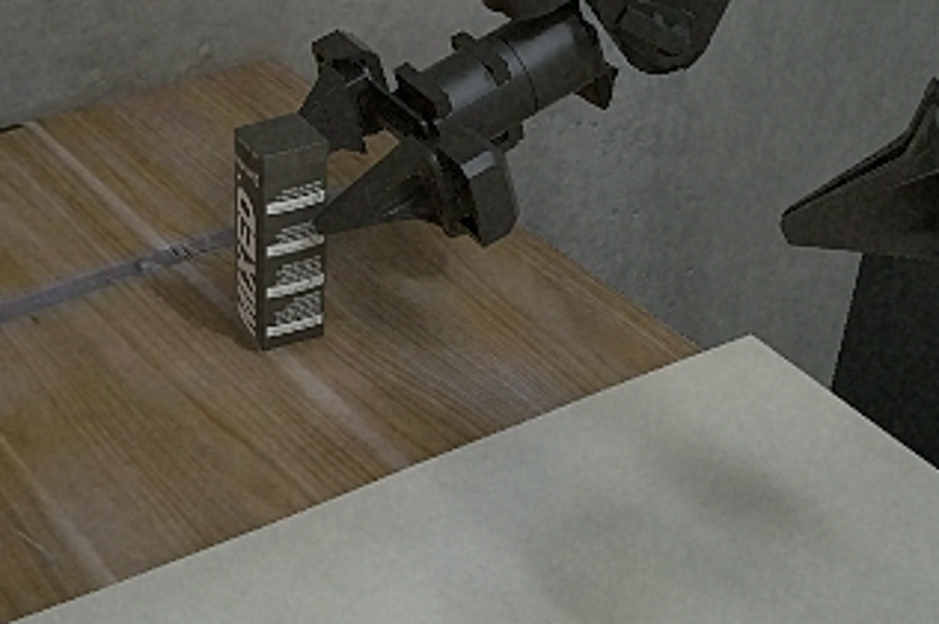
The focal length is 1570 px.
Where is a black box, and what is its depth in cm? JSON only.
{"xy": [298, 262], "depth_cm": 91.0}
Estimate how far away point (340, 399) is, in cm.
90.1
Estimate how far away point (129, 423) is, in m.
0.879
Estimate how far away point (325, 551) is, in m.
0.777
